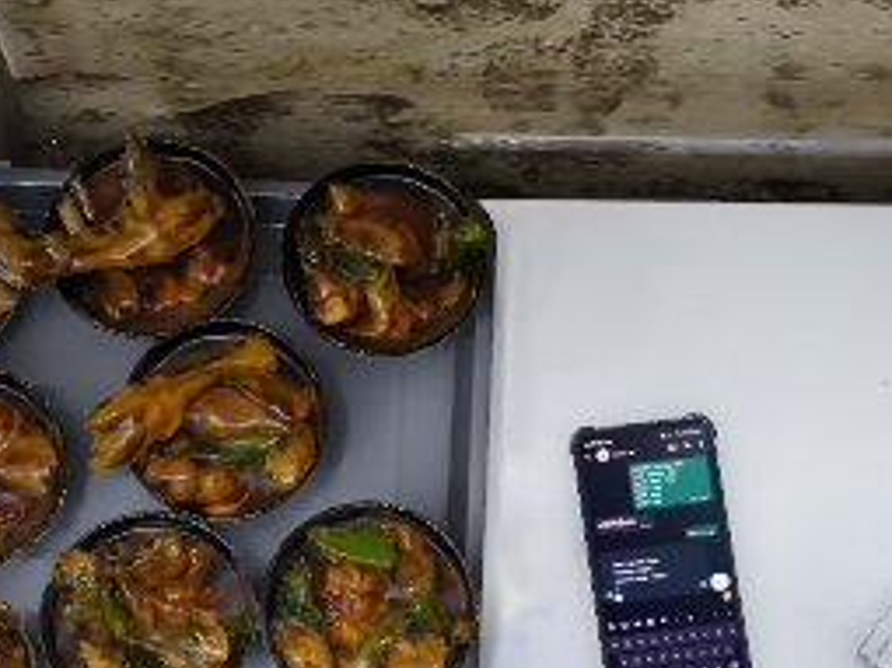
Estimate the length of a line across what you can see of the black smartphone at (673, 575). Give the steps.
Real size ~ 7.5 cm
Endpoints: (592, 587), (735, 566)
Apparent size = sqrt((735 - 592)**2 + (587 - 566)**2) = 145 px
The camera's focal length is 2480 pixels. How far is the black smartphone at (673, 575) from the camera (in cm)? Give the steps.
Distance = focal length * real size / apparent size = 2480 * 7.5 / 145 = 128.3 cm
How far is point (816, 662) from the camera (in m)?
1.28
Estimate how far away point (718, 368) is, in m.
1.32
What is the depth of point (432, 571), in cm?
123.0
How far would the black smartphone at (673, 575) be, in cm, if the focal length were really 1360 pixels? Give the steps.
Distance = focal length * real size / apparent size = 1360 * 7.5 / 145 = 70.3 cm
